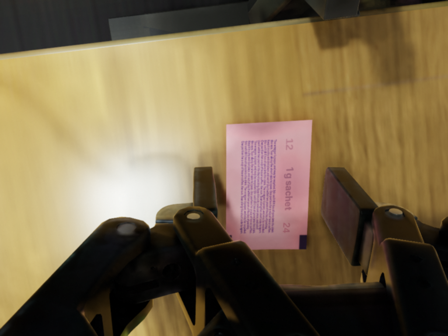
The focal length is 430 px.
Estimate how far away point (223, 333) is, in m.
0.085
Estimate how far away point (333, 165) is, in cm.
18.0
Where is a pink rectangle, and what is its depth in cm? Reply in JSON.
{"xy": [279, 156], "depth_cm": 17.5}
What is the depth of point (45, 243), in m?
0.176
